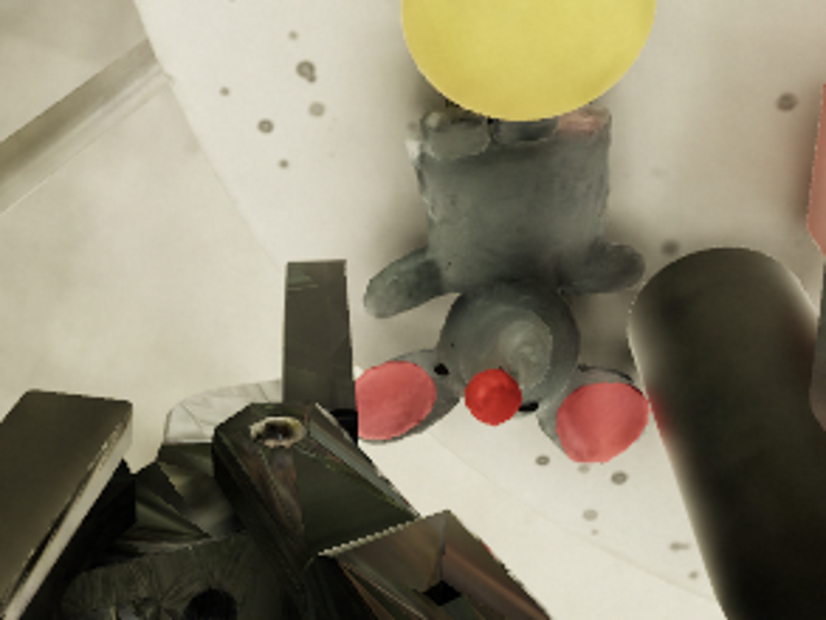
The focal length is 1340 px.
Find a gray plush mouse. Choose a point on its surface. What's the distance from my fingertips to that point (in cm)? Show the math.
Where the fingertips would meet: pixel (572, 313), depth: about 16.8 cm
Gray plush mouse: pixel (525, 232), depth: about 22.2 cm
Forward = object depth - fingertip depth = 22.2 - 16.8 = 5.4 cm
Right of the fingertips: about 0.5 cm
Down from the fingertips: about -0.7 cm
Straight-line distance = sqrt(forward^2 + right^2 + down^2) = sqrt(5.4^2 + 0.5^2 + (-0.7)^2) = 5.5 cm
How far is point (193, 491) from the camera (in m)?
0.121
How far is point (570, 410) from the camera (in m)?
0.242
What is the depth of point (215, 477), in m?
0.119
